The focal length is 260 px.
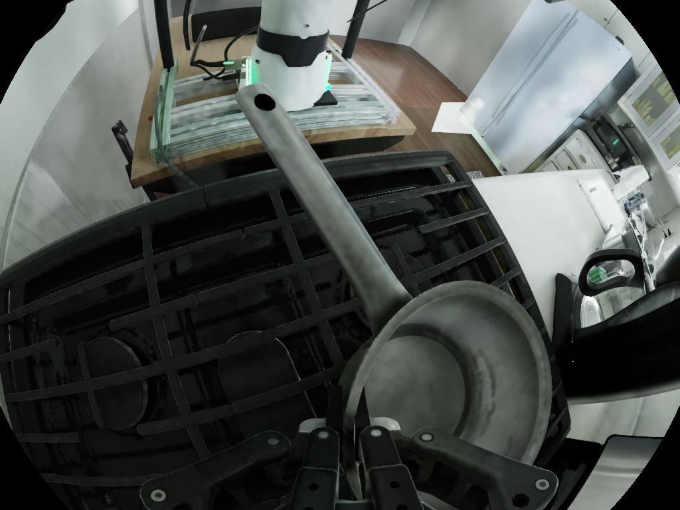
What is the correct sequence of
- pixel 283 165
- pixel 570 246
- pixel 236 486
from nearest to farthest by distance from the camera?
pixel 236 486 → pixel 283 165 → pixel 570 246

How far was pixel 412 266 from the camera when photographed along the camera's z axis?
30.8 centimetres

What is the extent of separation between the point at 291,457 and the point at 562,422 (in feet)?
1.477

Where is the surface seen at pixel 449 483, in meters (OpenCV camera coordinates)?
(0.043, 0.090, 0.066)

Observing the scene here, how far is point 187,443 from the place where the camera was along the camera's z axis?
0.627 ft

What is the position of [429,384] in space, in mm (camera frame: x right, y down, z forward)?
(74, 107, 183)

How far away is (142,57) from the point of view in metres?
0.922

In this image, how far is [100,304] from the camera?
0.207 m

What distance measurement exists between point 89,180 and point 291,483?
37.80 inches

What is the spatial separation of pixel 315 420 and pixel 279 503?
0.160m

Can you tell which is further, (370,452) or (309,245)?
(309,245)

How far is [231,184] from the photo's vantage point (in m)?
0.257

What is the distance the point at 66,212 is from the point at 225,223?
60.1 cm

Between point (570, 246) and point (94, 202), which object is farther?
point (94, 202)

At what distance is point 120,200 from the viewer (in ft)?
2.465

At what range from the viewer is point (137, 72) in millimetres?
879

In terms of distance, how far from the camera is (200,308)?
253 millimetres
